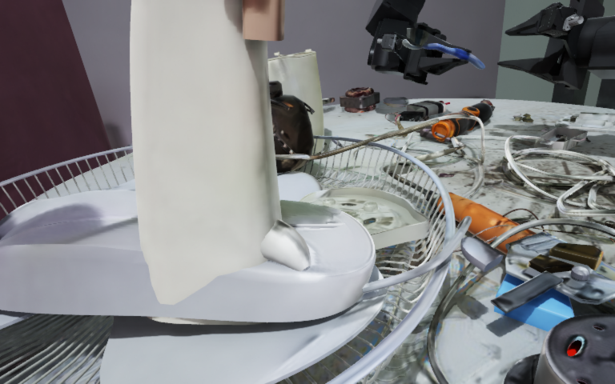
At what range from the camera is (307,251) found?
0.194m

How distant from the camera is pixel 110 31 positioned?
1435mm

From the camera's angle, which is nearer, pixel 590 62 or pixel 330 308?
pixel 330 308

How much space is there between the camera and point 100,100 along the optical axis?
4.968ft

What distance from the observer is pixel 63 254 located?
0.199 meters

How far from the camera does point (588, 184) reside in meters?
0.425

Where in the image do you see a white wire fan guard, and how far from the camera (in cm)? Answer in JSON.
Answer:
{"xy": [440, 263], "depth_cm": 21.2}

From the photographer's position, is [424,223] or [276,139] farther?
[276,139]

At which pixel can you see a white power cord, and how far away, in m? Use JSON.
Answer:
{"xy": [595, 177], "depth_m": 0.398}

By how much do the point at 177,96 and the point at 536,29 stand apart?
0.424 m

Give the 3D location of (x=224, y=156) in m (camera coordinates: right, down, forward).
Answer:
(-0.039, -0.017, 0.169)

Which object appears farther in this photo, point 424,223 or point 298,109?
point 298,109

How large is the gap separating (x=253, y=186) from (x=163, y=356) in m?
0.119

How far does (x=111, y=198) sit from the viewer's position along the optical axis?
0.821ft

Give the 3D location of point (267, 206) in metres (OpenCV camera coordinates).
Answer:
(-0.021, 0.008, 0.187)

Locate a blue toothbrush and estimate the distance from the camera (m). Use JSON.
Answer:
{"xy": [412, 34], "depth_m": 0.525}

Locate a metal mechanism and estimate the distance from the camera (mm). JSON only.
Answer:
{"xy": [555, 265], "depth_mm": 252}

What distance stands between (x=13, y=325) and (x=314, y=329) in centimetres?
24.3

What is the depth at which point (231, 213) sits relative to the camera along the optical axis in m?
0.182

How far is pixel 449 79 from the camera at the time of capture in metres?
1.920

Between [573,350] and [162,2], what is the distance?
0.872 ft
